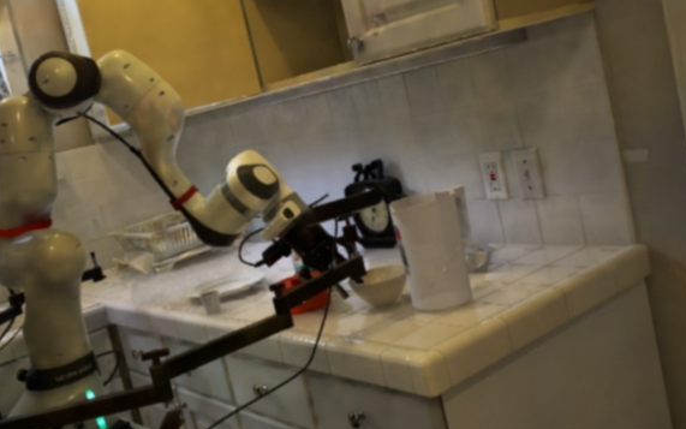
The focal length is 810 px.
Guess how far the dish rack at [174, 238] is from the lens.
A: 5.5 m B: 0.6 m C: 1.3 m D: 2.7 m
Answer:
D
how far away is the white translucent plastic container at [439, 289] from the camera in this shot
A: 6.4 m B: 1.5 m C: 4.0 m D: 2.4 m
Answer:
B
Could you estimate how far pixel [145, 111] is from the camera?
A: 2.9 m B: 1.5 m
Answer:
B
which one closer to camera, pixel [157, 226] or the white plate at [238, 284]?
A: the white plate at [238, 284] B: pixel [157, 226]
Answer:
A
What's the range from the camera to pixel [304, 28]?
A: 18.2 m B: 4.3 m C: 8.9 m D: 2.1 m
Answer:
D
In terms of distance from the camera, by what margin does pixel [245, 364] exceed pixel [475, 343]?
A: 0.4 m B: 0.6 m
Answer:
A
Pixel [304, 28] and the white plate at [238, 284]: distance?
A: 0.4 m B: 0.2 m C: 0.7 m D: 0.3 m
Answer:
C
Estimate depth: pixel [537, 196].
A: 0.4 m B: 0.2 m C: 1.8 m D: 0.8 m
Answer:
C
